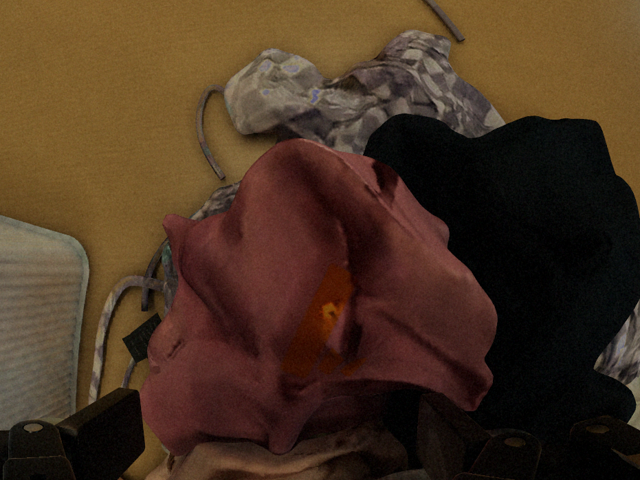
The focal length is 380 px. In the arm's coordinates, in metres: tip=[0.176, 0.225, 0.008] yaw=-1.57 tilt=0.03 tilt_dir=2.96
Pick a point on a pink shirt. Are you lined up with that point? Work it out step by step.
Pink shirt: at (293, 298)
Going straight down, the gripper lands at: (284, 382)
Offset right in the image ~ 0.004 m
Offset up in the image ~ 0.038 m
Image right, in the arm's axes = (cos(yaw), sin(yaw)) = (cos(-1.57), sin(-1.57)) = (0.001, -1.000)
Image up, in the arm's axes = (-sin(yaw), cos(yaw)) = (1.000, 0.001)
Move = offset right * image right + offset up * image up = 0.004 * (0.001, -1.000) + 0.038 * (1.000, 0.001) = (0.038, -0.004) m
Goal = tip + move = (0.176, 0.225) + (0.038, -0.004) = (0.214, 0.221) m
Distance to move = sqrt(0.038**2 + (-0.004)**2) = 0.038 m
Lined up (within 0.02 m)? 0.038 >= 0.02, so no
